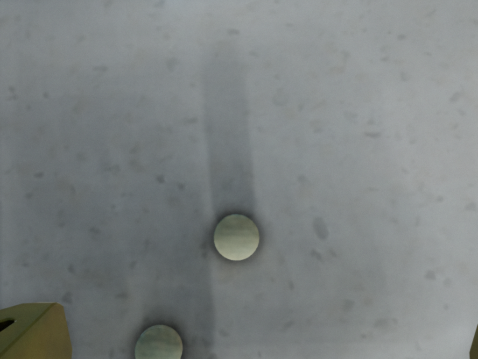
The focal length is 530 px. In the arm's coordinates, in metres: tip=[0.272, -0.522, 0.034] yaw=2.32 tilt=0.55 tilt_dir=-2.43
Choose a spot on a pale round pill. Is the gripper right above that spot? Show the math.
Pale round pill: pixel (240, 233)
Where the gripper would land: (255, 293)
Offset right in the picture ~ -0.004 m
Offset up in the picture ~ 0.016 m
Picture right, in the arm's axes = (cos(yaw), sin(yaw)) = (cos(2.32), sin(2.32)) = (-0.681, 0.732)
Picture up, in the arm's axes = (-sin(yaw), cos(yaw)) = (-0.732, -0.681)
Move = offset right * picture right + offset up * picture up = -0.004 * (-0.681, 0.732) + 0.016 * (-0.732, -0.681) = (-0.009, -0.014) m
New position = tip + move = (0.272, -0.522) + (-0.009, -0.014) = (0.263, -0.536) m
Length of the move = sqrt((-0.009)**2 + (-0.014)**2) = 0.017 m
Lined up (within 0.02 m)? 0.017 < 0.02, so yes
